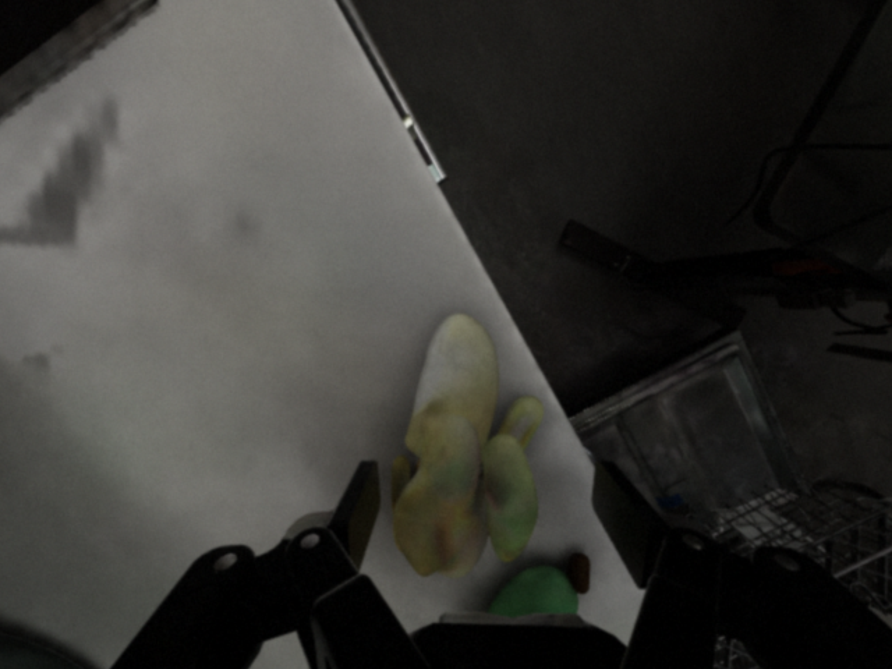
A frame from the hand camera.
Could you work out how far sideways the hand has to go to line up with the point at (53, 531)? -> 28.0cm left
Check: the point at (322, 183) lies to the left of the end effector? -> yes
Question for the scene: gripper goes 9cm ahead in its facing direction — is the point at (322, 183) still beyond it? -> no
How far forward is the point at (455, 264), measured from the fingertips along where the gripper points? -> approx. 6.7cm
Determine the left-right offset of the point at (455, 264) from the fingertips. -> 1.2cm left
How much does the wrist need to advance for the fingertips to be even with the point at (53, 531)? -> approx. 5.8cm
